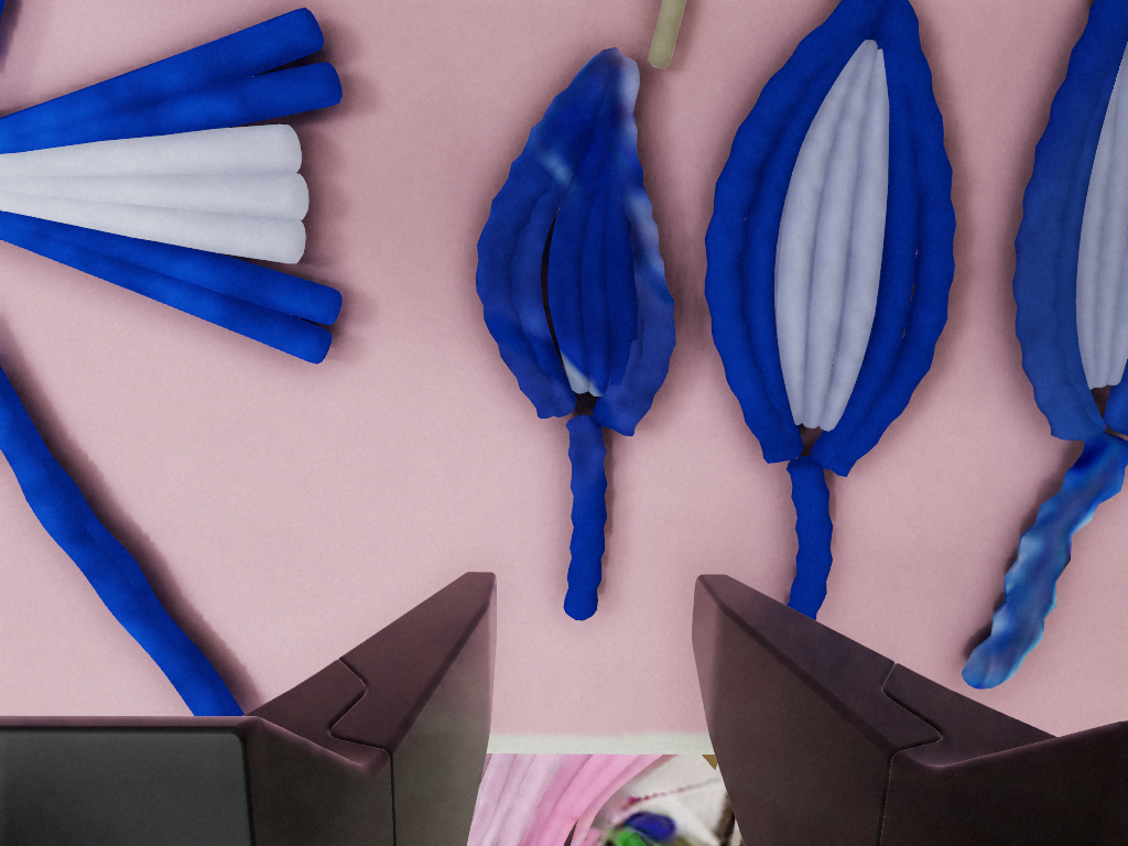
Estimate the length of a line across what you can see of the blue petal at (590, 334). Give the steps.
Real size ≈ 2.7 cm
Edge pixels: (499, 349), (673, 322)
Size in the image = √((673 − 499)² + (349 − 322)²) = 176 px
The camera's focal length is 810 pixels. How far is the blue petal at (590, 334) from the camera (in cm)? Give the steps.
Distance = focal length × real size / size in the image = 810 × 2.7 / 176 = 12.4 cm
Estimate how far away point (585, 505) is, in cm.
13.5
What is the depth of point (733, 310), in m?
0.126
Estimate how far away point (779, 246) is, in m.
0.127
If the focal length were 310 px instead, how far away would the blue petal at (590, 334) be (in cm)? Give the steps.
Distance = focal length × real size / size in the image = 310 × 2.7 / 176 = 4.8 cm
